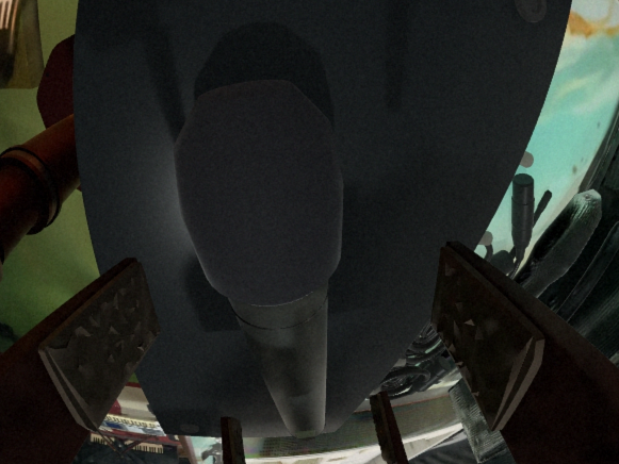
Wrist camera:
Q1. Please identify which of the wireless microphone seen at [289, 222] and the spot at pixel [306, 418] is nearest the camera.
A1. wireless microphone seen at [289, 222]

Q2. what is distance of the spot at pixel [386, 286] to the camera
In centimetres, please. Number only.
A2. 17.7

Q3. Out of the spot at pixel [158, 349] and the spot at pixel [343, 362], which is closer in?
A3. spot at pixel [158, 349]

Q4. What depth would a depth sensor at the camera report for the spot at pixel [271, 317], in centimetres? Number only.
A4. 10.4

